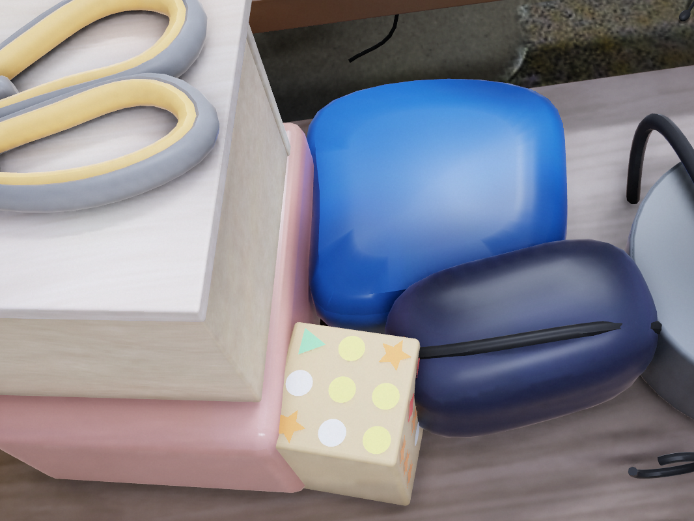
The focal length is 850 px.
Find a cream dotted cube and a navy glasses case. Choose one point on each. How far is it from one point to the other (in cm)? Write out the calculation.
Cream dotted cube: at (361, 396), depth ≈ 34.6 cm
Navy glasses case: at (562, 297), depth ≈ 36.2 cm
Difference across the image ≈ 9.3 cm
Depth difference = 36.2 - 34.6 = 1.6 cm
Total distance = √(difference across the image² + depth difference²) = √(9.3² + 1.6²) = 9.4 cm
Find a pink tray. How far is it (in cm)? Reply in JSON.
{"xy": [170, 452], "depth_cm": 34.4}
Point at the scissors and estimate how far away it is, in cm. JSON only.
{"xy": [162, 64], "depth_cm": 28.2}
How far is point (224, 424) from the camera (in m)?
0.34
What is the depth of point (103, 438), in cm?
34.1
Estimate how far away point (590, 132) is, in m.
0.49
